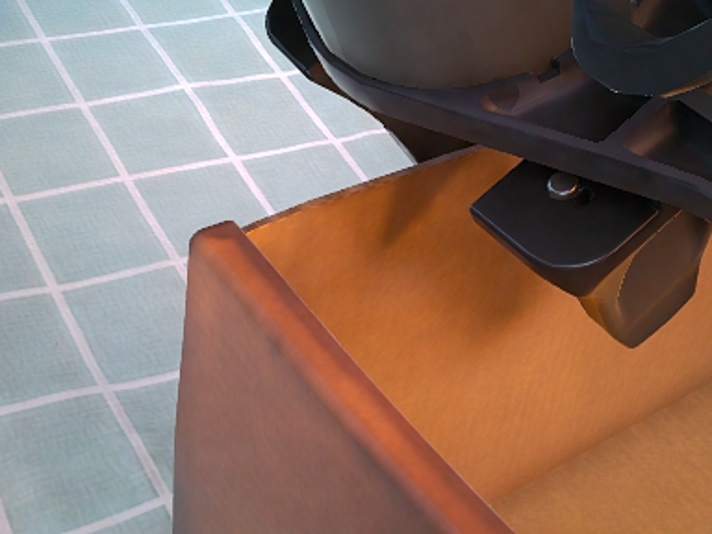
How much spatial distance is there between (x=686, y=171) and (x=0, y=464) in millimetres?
221

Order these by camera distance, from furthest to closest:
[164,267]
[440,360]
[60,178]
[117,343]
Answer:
[60,178], [164,267], [117,343], [440,360]

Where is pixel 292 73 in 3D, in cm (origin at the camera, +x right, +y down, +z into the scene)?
(-2.5, -7.5, 51.3)

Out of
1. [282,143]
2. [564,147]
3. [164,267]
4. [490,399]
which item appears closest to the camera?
[564,147]

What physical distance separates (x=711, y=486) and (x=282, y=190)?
0.18 meters

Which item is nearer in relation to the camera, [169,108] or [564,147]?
[564,147]

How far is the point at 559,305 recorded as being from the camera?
312 mm

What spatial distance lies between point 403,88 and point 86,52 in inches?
12.88

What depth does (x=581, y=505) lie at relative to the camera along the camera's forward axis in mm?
353

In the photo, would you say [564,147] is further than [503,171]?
No

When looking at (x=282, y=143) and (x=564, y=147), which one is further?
(x=282, y=143)

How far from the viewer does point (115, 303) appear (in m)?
0.40

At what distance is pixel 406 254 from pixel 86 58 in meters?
0.28

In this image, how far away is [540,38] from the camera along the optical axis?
7.59 inches

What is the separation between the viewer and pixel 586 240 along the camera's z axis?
0.665 ft

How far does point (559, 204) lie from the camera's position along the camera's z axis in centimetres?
20.8

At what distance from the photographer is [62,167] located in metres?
0.45

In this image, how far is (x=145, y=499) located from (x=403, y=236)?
0.12 m

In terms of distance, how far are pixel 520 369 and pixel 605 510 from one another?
59mm

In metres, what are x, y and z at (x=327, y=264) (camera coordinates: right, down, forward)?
(-0.005, -0.001, 0.248)

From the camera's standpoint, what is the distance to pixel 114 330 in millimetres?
390

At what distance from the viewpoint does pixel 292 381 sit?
0.20 meters

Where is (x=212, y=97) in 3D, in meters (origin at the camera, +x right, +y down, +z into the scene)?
(-0.053, -0.063, 0.491)
